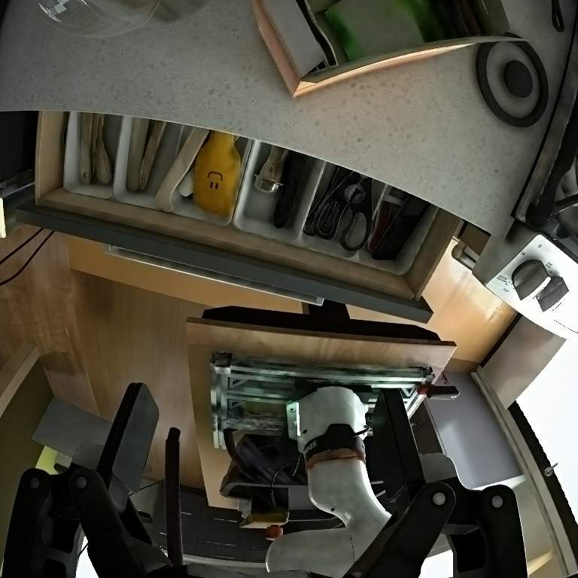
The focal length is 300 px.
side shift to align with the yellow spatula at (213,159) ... left 8.7 cm
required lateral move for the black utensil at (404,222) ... right
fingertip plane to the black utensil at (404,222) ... 32.7 cm
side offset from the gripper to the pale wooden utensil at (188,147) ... left 12.0 cm
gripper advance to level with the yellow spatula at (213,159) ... 30.4 cm
